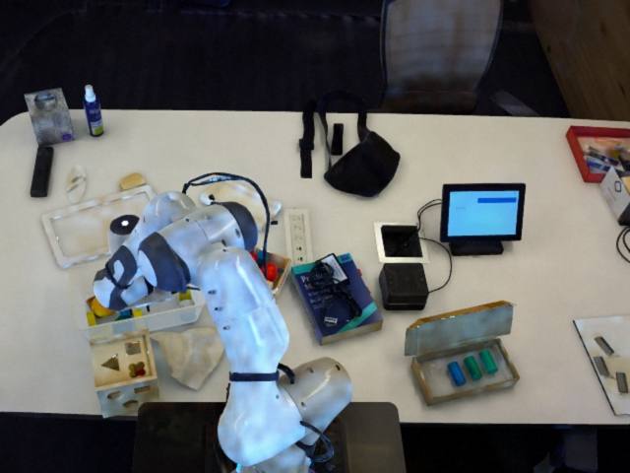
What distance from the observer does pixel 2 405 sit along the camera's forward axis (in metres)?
1.728

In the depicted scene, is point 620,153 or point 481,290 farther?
point 620,153

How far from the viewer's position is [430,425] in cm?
183.8

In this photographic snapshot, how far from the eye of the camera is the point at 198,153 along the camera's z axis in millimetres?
2333

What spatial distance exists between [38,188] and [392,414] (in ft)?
4.094

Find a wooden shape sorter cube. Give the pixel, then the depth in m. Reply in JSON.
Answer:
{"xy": [127, 387], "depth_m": 1.654}

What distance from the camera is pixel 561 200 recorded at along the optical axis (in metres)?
2.385

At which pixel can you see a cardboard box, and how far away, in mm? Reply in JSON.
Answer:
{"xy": [437, 388], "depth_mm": 1871}

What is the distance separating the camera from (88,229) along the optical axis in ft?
6.831

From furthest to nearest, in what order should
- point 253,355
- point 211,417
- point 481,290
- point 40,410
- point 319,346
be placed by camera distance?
point 481,290, point 319,346, point 40,410, point 211,417, point 253,355

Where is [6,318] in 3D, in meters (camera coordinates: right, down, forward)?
(-0.816, 0.217, 1.876)

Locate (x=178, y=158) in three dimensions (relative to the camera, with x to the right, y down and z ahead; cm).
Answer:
(-44.4, -25.5, 230.9)

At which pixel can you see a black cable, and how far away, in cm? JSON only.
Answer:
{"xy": [339, 279], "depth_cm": 196.4}

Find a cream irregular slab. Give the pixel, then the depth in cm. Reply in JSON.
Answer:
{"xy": [192, 366], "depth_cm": 180.7}

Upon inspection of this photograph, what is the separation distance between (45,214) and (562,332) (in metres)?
1.547

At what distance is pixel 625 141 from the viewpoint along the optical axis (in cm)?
260.0

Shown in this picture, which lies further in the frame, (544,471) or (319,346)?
(544,471)

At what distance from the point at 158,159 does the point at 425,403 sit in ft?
3.736

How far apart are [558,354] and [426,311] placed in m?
0.385

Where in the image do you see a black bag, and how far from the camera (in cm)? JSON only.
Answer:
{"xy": [362, 160], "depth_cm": 230.2}

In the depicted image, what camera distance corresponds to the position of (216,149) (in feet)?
7.722

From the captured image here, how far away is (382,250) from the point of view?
7.088 ft

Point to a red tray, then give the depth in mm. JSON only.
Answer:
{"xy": [594, 131], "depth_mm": 2590}
